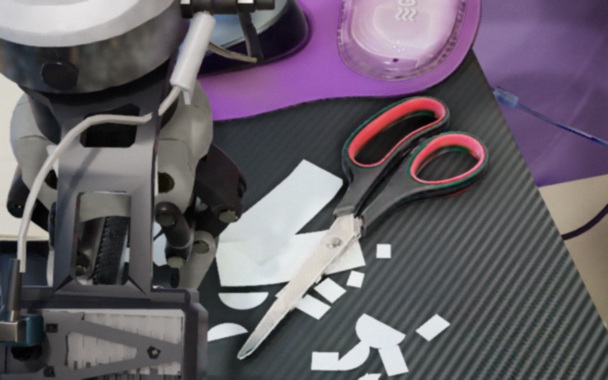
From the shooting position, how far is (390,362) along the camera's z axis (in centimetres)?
51.3

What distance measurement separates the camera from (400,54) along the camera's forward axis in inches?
25.34

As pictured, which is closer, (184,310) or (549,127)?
(184,310)

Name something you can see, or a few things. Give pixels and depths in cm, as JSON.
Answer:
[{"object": "white paper snippet", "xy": [336, 291], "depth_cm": 54.2}, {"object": "oblong scrap", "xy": [430, 331], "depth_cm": 52.4}, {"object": "long white paper strip", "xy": [268, 219], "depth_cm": 57.5}, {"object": "half circle scrap", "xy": [372, 332], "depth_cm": 52.5}]

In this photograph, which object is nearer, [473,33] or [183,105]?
[183,105]

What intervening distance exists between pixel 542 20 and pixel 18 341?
3.905ft

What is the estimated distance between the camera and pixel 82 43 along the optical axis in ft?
1.257

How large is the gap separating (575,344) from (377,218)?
0.111 m

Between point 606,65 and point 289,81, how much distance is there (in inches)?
38.94

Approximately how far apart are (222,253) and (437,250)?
10.2cm

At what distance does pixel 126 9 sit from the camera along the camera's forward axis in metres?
0.381

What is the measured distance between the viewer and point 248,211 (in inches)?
22.82

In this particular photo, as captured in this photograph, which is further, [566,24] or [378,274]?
[566,24]

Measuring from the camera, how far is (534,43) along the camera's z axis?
1492 mm

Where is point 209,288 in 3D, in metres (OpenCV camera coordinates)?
(-0.044, 0.046, 0.551)

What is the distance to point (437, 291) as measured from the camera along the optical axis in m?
0.542

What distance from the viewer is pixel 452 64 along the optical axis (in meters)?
0.649

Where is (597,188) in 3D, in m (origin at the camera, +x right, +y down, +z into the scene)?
(0.419, -0.002, 1.680)
